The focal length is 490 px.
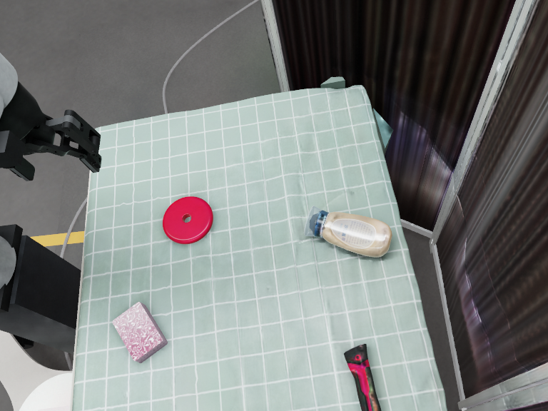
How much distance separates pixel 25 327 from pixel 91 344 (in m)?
0.316

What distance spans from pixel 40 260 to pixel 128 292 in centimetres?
25.5

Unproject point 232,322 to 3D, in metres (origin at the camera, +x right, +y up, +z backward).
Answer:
(-0.072, -0.203, -0.858)

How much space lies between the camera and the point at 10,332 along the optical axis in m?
1.125

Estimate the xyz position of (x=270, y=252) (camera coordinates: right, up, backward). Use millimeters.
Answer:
(-6, -87, -909)

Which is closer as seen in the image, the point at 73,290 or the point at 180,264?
the point at 180,264

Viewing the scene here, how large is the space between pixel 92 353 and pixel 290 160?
0.506m

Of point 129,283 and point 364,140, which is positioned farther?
point 364,140

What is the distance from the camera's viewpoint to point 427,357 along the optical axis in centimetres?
78.8

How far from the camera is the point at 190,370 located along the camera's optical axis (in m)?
0.838

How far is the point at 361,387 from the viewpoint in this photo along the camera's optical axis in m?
0.762

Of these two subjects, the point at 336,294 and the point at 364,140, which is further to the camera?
the point at 364,140

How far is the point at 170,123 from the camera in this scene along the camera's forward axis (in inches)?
42.29

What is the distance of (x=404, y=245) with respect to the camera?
2.882 ft

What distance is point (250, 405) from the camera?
79.5 cm

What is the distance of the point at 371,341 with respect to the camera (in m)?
0.814
